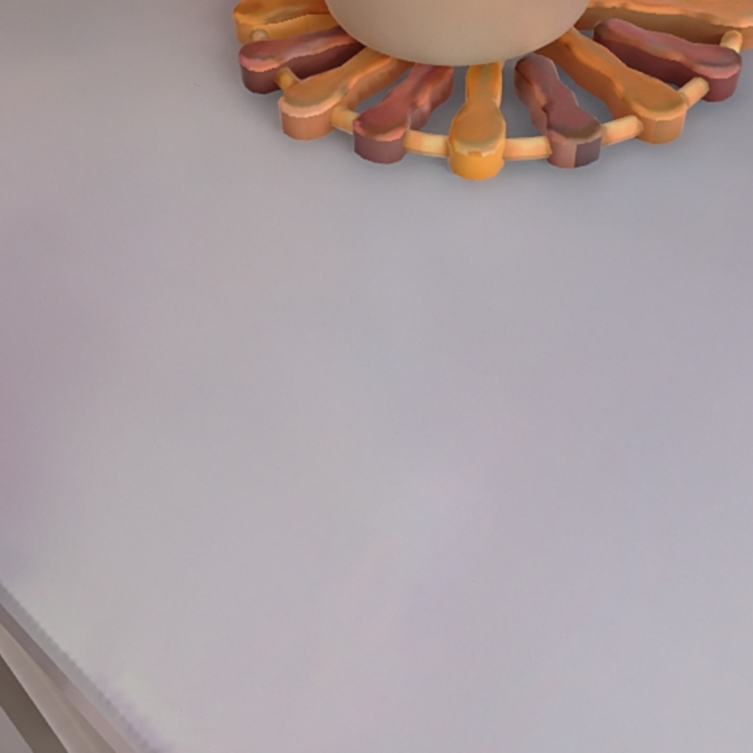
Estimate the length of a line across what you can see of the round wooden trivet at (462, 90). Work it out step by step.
Actual size ≈ 14.1 cm
Edge pixels: (248, 90), (736, 90)
Apparent size = 736 - 248 = 488 px
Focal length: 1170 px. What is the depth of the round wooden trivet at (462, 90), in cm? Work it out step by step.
Depth = focal length · actual size / apparent size = 1170 · 14.1 / 488 = 33.8 cm
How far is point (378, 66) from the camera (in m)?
0.342
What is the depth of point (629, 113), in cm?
32.6
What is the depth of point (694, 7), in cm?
35.2
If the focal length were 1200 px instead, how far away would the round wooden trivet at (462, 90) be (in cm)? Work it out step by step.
Depth = focal length · actual size / apparent size = 1200 · 14.1 / 488 = 34.7 cm
